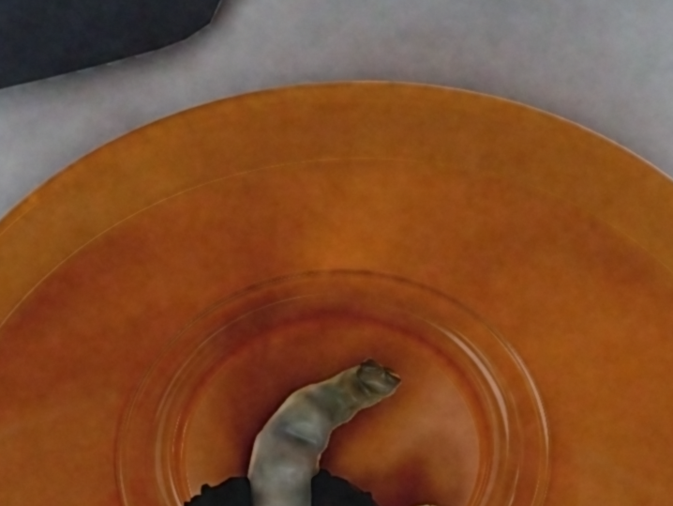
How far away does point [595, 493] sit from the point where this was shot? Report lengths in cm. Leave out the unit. 17.0
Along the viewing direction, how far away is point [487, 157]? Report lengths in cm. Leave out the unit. 12.2
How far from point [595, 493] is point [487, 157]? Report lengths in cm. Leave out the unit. 8.7
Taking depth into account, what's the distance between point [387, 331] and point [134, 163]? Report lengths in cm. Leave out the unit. 7.2
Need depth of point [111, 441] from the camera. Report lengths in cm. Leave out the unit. 16.5
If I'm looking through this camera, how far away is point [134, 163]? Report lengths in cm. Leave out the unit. 11.8
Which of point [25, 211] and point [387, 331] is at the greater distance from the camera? point [387, 331]
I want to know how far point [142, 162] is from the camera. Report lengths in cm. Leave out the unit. 11.8
